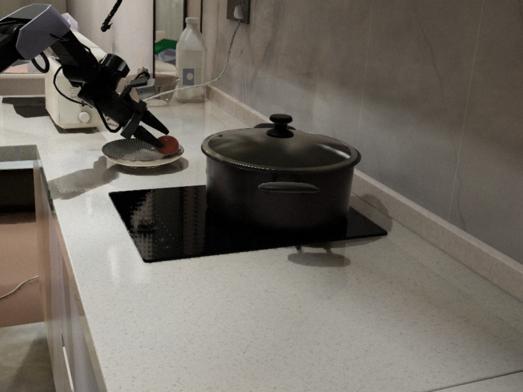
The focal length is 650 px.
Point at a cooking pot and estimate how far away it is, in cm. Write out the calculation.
Position in the image: (327, 192)
Edges: (205, 188), (350, 191)
Size in the image = sqrt((350 - 205)**2 + (191 - 188)**2) = 145 px
Actual size ~ 25.0 cm
Depth = focal length * actual size / size in the image = 650 * 25.0 / 145 = 112.1 cm
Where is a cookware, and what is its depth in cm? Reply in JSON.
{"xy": [257, 148], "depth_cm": 108.9}
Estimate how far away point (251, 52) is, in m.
1.811
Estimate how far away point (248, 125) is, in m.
1.823
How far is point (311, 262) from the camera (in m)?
0.994
